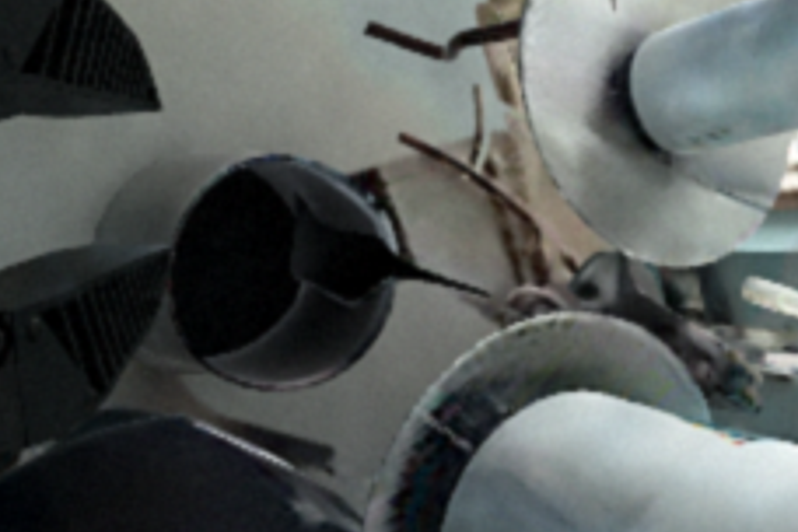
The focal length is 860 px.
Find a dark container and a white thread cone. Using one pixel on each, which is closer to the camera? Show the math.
Dark container: pixel (278, 264), depth ~ 33.5 cm
White thread cone: pixel (715, 78), depth ~ 22.7 cm
Comparison: 22.7 < 33.5
Answer: white thread cone
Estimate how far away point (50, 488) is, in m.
0.169
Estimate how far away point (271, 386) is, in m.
0.234
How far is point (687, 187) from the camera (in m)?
0.280
